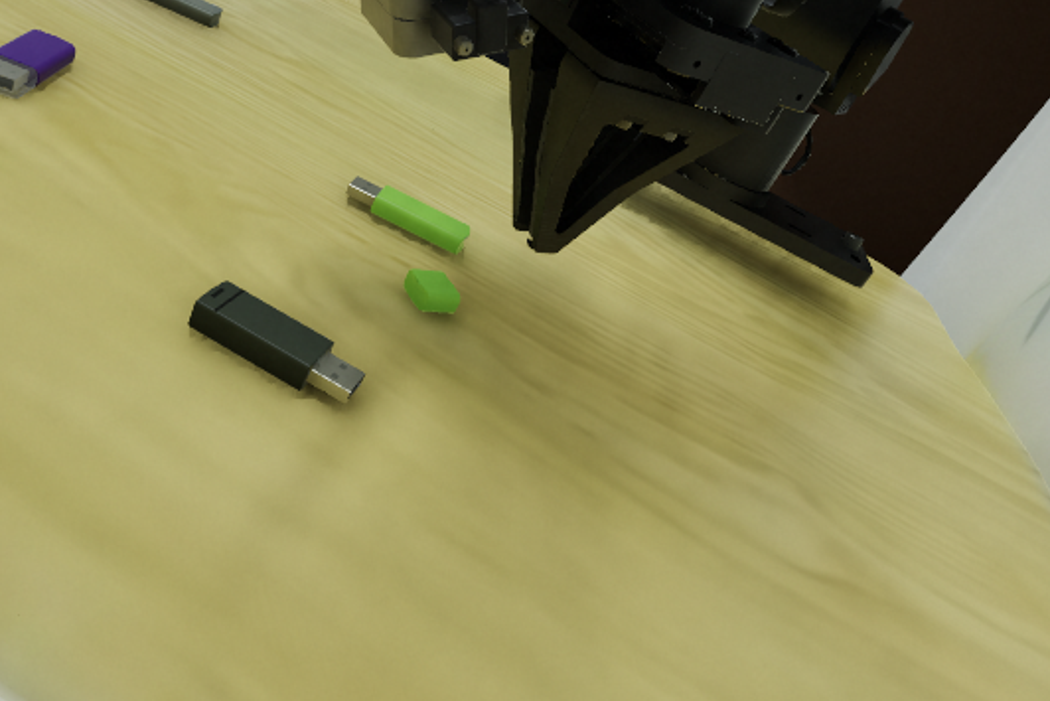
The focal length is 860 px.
Operator: What's the overall length of the black usb drive at <212, 314>? I need it in metres. Number only.
Robot: 0.050
Operator: How much distance lies between the black usb drive at <212, 314> and the purple usb drive at <32, 48>, point to point? I need it in metres. Number only.
Robot: 0.165
Operator: Who is nearer to the camera, the black usb drive at <212, 314> or the gray usb drive at <194, 2>?
Robot: black usb drive
